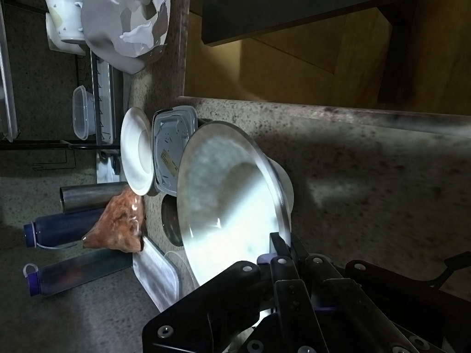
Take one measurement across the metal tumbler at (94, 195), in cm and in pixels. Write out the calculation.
Actual size ≈ 7.7 cm
Edge pixels: (93, 183), (95, 208)
Apparent size = √((95 − 93)² + (208 − 183)²) = 25 px
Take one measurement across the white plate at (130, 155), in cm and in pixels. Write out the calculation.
Actual size ≈ 22.5 cm
Edge pixels: (133, 106), (139, 195)
Apparent size = √((139 − 133)² + (195 − 106)²) = 89 px
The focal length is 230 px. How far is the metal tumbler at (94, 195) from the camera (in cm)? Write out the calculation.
Distance = focal length × actual size / apparent size = 230 × 7.7 / 25 = 70.8 cm
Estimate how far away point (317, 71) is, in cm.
90.2
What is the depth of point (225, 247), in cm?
27.1
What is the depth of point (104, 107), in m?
0.824
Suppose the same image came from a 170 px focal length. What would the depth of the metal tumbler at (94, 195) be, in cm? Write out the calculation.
Distance = focal length × actual size / apparent size = 170 × 7.7 / 25 = 52.4 cm
